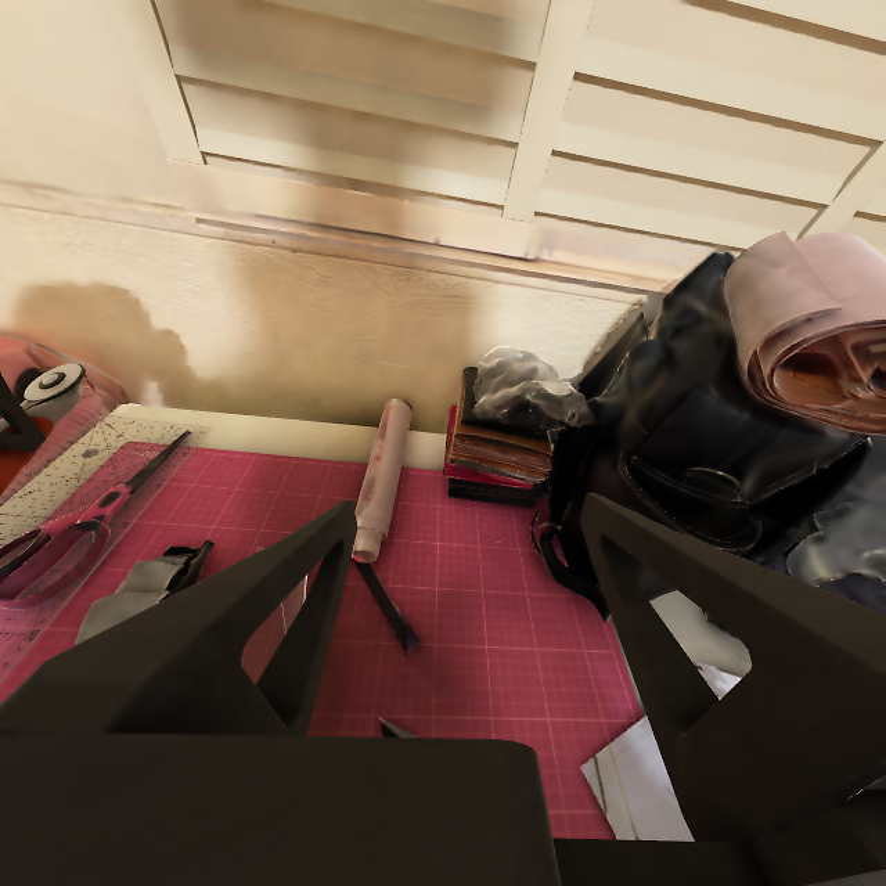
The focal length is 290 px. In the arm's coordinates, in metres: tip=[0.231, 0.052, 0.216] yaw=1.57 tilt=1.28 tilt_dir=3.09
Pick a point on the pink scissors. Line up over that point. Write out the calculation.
Pink scissors: pixel (28, 565)
Going straight down, the gripper lands at: (419, 635)
Gap right in the image ≈ -0.348 m
Gap up in the image ≈ 0.036 m
Image right, in the arm's axes = (cos(yaw), sin(yaw)) = (cos(1.57), sin(1.57)) = (0.001, 1.000)
Image up, in the arm's axes = (-sin(yaw), cos(yaw)) = (-1.000, 0.001)
Move = gap right × image right + gap up × image up = -0.348 × (0.001, 1.000) + 0.036 × (-1.000, 0.001) = (-0.036, -0.348) m
New position = tip + move = (0.231, 0.052) + (-0.036, -0.348) = (0.195, -0.296) m
Distance to move = √((-0.036)² + (-0.348)²) = 0.350 m
Already lined up (within 0.02 m)? 0.350 ≥ 0.02, so no
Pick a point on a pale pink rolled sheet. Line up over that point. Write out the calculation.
Pale pink rolled sheet: pixel (384, 474)
Going straight down, the gripper lands at: (419, 635)
Gap right in the image ≈ -0.056 m
Gap up in the image ≈ 0.159 m
Image right, in the arm's axes = (cos(yaw), sin(yaw)) = (cos(1.57), sin(1.57)) = (0.001, 1.000)
Image up, in the arm's axes = (-sin(yaw), cos(yaw)) = (-1.000, 0.001)
Move = gap right × image right + gap up × image up = -0.056 × (0.001, 1.000) + 0.159 × (-1.000, 0.001) = (-0.159, -0.056) m
New position = tip + move = (0.231, 0.052) + (-0.159, -0.056) = (0.072, -0.004) m
Distance to move = √((-0.159)² + (-0.056)²) = 0.169 m
Already lined up (within 0.02 m)? 0.169 ≥ 0.02, so no
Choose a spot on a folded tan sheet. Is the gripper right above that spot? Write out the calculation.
Folded tan sheet: pixel (482, 438)
Going straight down, the gripper lands at: (419, 635)
Gap right in the image ≈ 0.050 m
Gap up in the image ≈ 0.165 m
Image right, in the arm's axes = (cos(yaw), sin(yaw)) = (cos(1.57), sin(1.57)) = (0.001, 1.000)
Image up, in the arm's axes = (-sin(yaw), cos(yaw)) = (-1.000, 0.001)
Move = gap right × image right + gap up × image up = 0.050 × (0.001, 1.000) + 0.165 × (-1.000, 0.001) = (-0.165, 0.050) m
New position = tip + move = (0.231, 0.052) + (-0.165, 0.050) = (0.066, 0.102) m
Distance to move = √((-0.165)² + 0.050²) = 0.172 m
Lined up (within 0.02 m)? 0.172 ≥ 0.02, so no
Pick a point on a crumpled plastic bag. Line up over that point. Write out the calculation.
Crumpled plastic bag: pixel (510, 385)
Going straight down, the gripper lands at: (419, 635)
Gap right in the image ≈ 0.075 m
Gap up in the image ≈ 0.208 m
Image right, in the arm's axes = (cos(yaw), sin(yaw)) = (cos(1.57), sin(1.57)) = (0.001, 1.000)
Image up, in the arm's axes = (-sin(yaw), cos(yaw)) = (-1.000, 0.001)
Move = gap right × image right + gap up × image up = 0.075 × (0.001, 1.000) + 0.208 × (-1.000, 0.001) = (-0.208, 0.075) m
New position = tip + move = (0.231, 0.052) + (-0.208, 0.075) = (0.023, 0.127) m
Distance to move = √((-0.208)² + 0.075²) = 0.221 m
Already lined up (within 0.02 m)? 0.221 ≥ 0.02, so no
